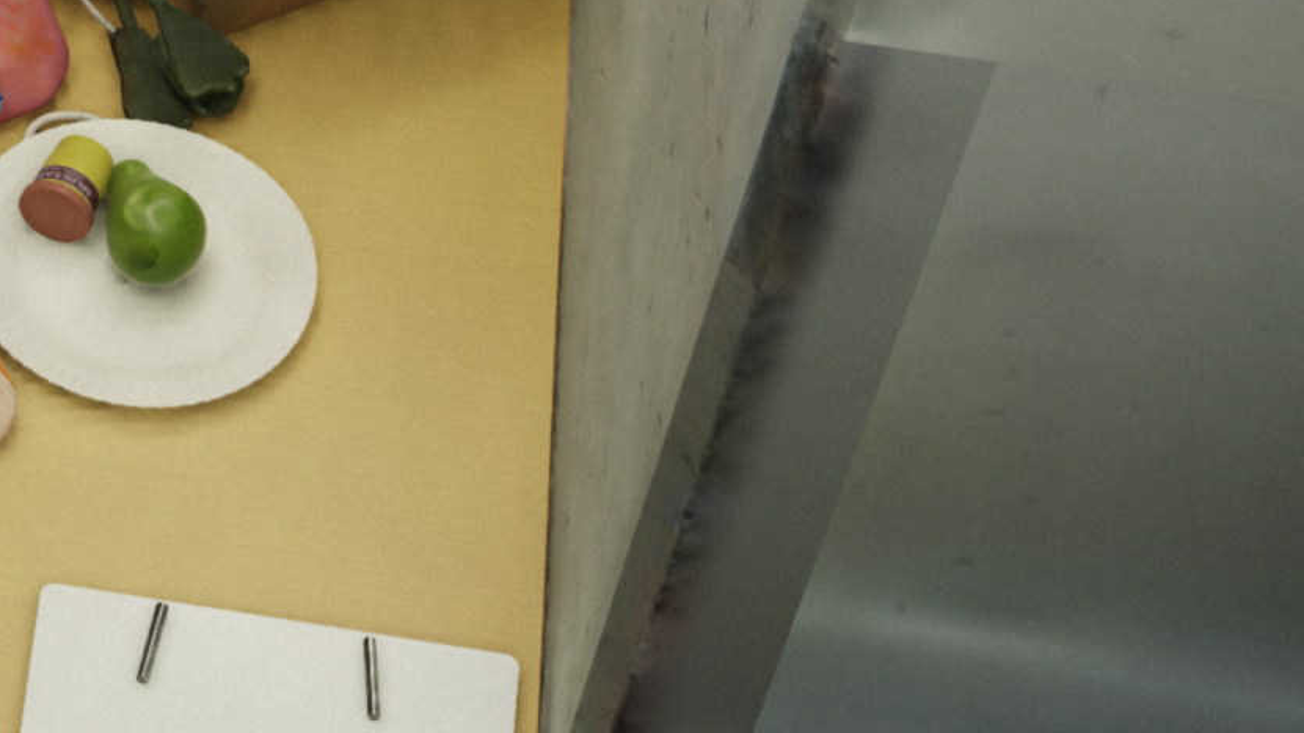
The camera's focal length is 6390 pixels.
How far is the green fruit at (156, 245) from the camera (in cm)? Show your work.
True span ≈ 7.3 cm
Edge pixels: (156, 174), (156, 285)
Span in the image = 285 − 174 = 111 px
Depth = focal length × true span ÷ span in the image = 6390 × 7.3 ÷ 111 = 420.2 cm
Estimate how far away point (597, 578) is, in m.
3.778
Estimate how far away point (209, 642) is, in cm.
392.0
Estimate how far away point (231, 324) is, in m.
4.075
